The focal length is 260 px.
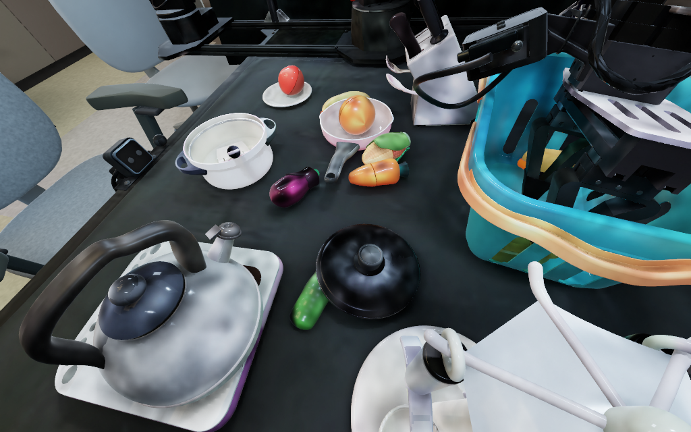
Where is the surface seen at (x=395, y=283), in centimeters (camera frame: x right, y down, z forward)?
(5.0, 6.8, 26.8)

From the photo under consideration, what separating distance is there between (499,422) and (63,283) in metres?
0.20

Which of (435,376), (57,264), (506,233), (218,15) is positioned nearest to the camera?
(435,376)

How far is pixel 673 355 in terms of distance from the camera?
6.8 centimetres

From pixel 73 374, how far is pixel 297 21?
85.3cm

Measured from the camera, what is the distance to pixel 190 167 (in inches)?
13.84

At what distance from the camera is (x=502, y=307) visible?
26.0cm

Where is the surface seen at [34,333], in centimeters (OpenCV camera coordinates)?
(-15.8, 6.0, 13.4)

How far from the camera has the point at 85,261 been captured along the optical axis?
0.14 metres

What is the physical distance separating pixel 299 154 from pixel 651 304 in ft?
1.46

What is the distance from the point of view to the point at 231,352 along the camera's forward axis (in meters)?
0.20

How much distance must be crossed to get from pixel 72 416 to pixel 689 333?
55.5 cm

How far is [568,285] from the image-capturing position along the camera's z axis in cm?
26.7

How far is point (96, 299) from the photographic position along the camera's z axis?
0.992 ft

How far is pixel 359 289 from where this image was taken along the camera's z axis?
26.2 cm

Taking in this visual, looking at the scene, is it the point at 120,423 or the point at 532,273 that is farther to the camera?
the point at 120,423

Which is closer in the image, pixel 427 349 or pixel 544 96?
pixel 427 349
